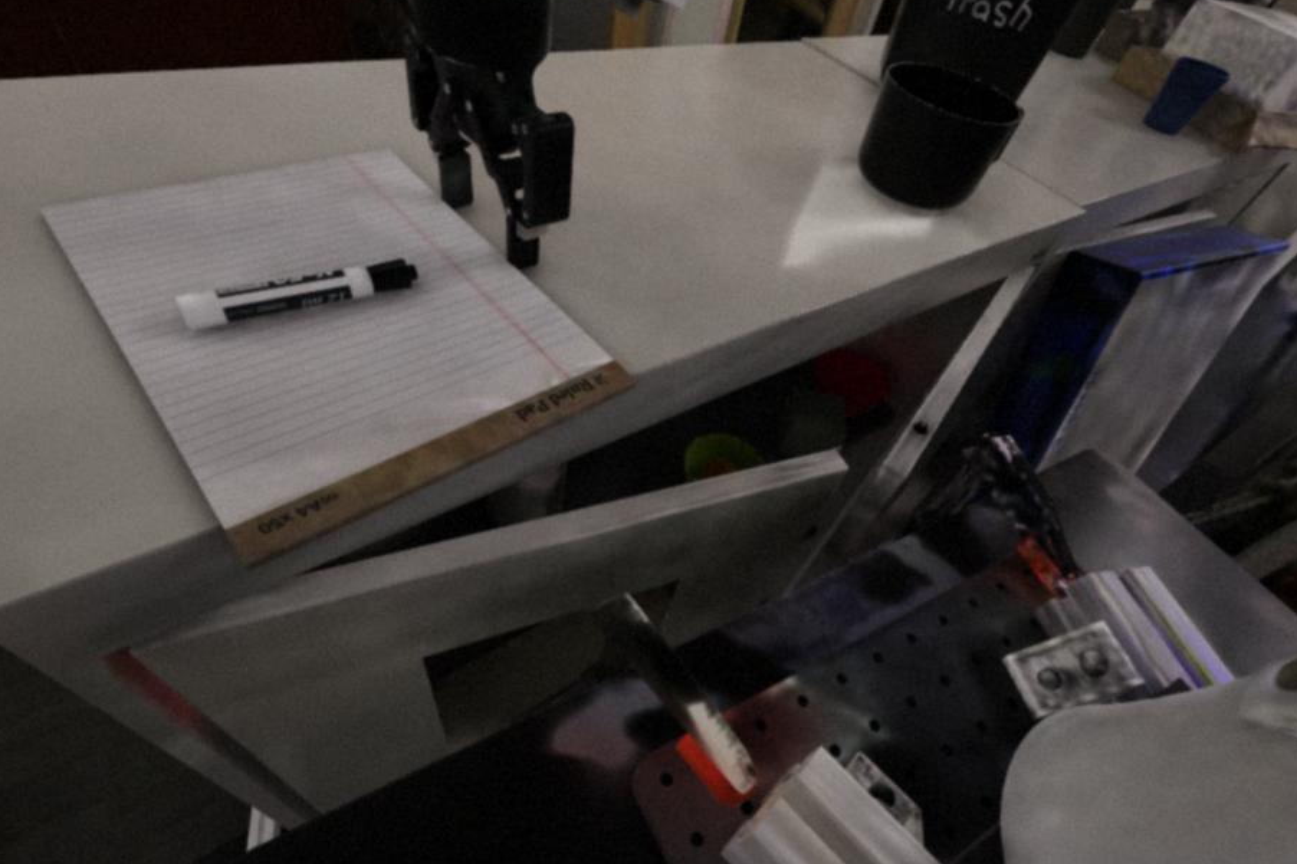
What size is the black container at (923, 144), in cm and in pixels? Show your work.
True size ≈ 12.0 cm
Opposite edges: (870, 116), (994, 161)
Apparent size = √((994 - 870)² + (161 - 116)²) = 132 px
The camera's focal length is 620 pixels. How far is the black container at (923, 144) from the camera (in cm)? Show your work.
Depth = focal length × true size / apparent size = 620 × 12.0 / 132 = 56.4 cm
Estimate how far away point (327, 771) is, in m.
0.51
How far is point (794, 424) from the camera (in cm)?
81.4
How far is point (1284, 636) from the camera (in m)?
0.40
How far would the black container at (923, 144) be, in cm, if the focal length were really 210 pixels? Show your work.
Depth = focal length × true size / apparent size = 210 × 12.0 / 132 = 19.1 cm
